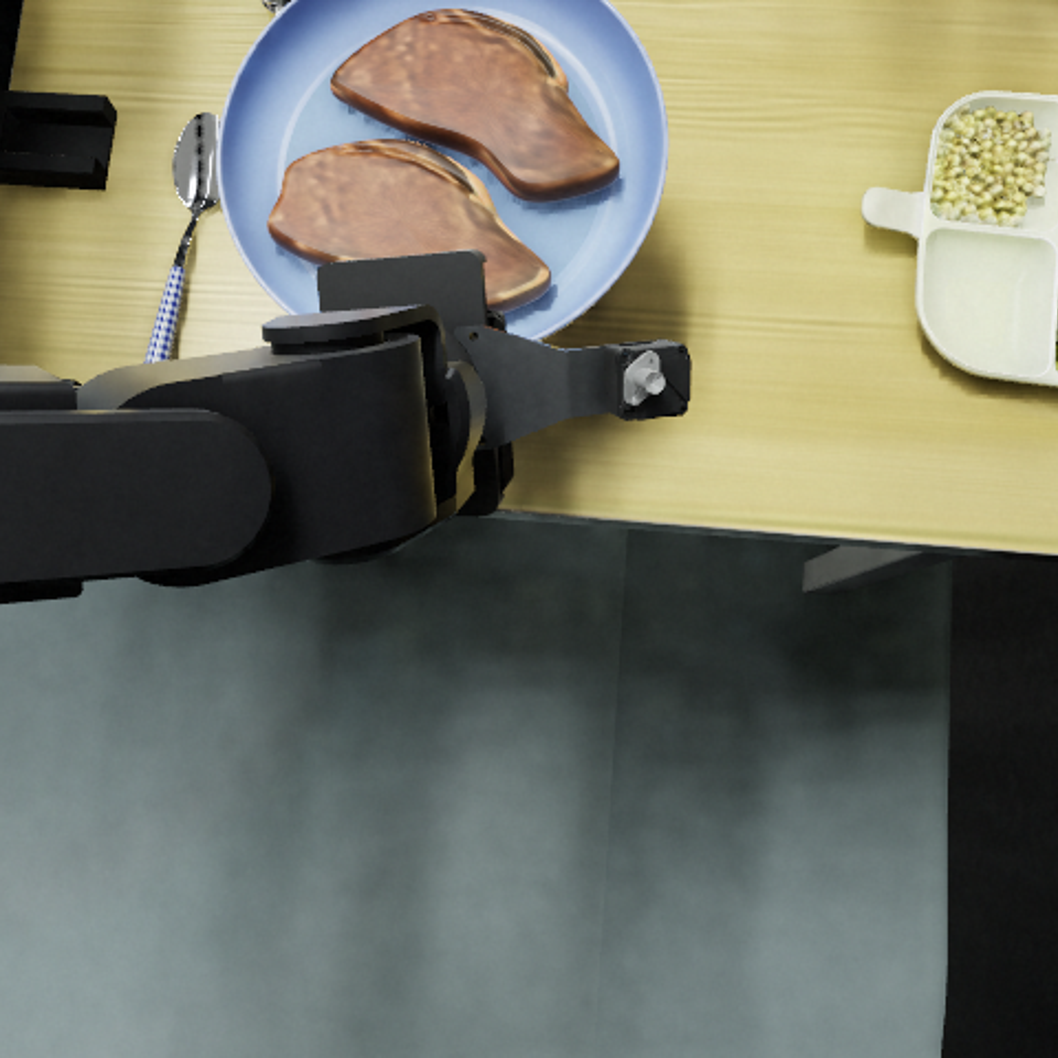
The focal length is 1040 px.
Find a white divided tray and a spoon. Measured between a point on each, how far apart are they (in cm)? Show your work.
White divided tray: at (970, 318), depth ≈ 59.0 cm
Spoon: at (199, 195), depth ≈ 64.4 cm
Gap across the image ≈ 45.8 cm
Depth gap = 64.4 − 59.0 = 5.4 cm
Distance = √(gap across the image² + depth gap²) = √(45.8² + 5.4²) = 46.1 cm
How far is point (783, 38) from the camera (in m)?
0.630
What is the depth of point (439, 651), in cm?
132.6
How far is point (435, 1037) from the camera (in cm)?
125.3
